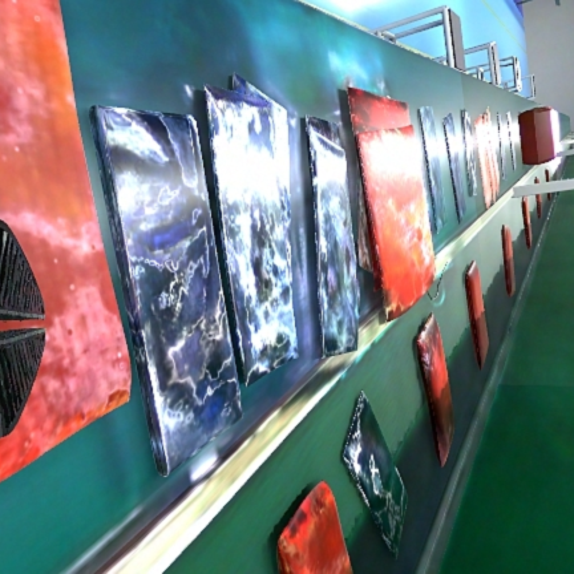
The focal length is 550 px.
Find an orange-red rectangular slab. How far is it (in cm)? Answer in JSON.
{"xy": [384, 202], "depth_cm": 59.0}
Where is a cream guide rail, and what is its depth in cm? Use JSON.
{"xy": [195, 512], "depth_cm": 31.4}
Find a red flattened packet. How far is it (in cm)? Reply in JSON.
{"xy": [308, 549], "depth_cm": 40.5}
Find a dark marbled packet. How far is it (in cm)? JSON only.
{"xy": [366, 472], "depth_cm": 54.3}
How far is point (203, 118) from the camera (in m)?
0.359
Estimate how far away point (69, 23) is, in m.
0.269
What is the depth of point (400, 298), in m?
0.621
